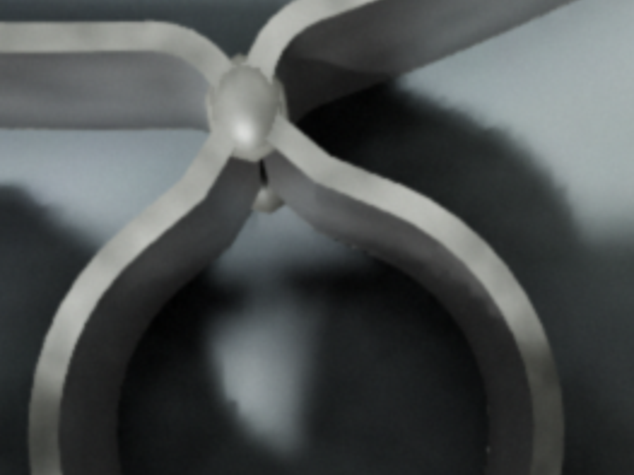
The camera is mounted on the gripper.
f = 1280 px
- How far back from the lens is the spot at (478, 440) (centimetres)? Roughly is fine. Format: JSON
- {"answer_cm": 11}
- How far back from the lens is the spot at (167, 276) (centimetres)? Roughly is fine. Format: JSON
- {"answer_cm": 10}
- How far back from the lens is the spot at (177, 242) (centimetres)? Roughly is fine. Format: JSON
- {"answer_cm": 10}
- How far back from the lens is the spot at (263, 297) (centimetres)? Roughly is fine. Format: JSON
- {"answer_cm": 11}
